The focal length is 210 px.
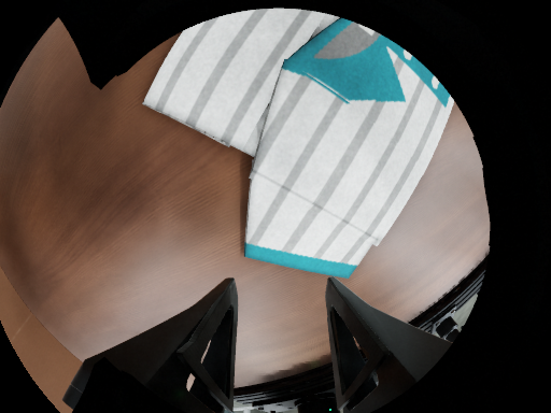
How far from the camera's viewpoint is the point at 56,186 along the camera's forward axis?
0.122 m

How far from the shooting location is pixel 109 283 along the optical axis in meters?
0.164

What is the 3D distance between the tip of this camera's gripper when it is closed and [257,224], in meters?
0.060

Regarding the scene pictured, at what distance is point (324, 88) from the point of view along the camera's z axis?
0.376ft

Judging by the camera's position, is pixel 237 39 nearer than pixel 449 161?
Yes

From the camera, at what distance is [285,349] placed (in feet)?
0.711

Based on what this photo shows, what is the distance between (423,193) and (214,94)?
0.630 ft

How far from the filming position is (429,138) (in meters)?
0.131

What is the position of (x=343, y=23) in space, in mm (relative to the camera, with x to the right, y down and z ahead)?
(48, -128, 97)

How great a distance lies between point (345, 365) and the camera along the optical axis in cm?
6.3

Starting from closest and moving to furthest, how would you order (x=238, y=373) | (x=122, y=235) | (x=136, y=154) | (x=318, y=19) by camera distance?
(x=318, y=19), (x=136, y=154), (x=122, y=235), (x=238, y=373)

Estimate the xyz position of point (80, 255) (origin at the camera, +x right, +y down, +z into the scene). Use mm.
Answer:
(-216, 54, 150)

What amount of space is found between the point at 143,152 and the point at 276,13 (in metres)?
0.135

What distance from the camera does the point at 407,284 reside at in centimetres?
19.8

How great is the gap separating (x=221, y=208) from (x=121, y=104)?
0.116 m

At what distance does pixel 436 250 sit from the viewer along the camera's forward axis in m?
0.186

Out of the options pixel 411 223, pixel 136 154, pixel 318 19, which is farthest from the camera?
pixel 411 223

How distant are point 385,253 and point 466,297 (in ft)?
0.820

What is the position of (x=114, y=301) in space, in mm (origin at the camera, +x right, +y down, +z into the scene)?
(-192, 114, 173)

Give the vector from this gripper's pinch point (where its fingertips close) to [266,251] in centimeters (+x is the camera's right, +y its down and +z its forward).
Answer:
(-0.9, -0.6, 6.1)

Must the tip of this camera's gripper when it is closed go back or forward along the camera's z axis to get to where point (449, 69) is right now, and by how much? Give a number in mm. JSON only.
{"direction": "back", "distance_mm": 86}

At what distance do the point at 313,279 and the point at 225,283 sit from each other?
0.378 ft

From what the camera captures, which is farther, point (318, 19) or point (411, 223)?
point (411, 223)

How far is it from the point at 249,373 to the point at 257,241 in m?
0.246

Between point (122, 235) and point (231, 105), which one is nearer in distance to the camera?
point (231, 105)

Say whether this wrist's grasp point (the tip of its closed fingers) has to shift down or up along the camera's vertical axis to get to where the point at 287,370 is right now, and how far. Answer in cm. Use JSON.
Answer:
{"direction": "down", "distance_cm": 20.8}

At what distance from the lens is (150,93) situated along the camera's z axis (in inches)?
4.15
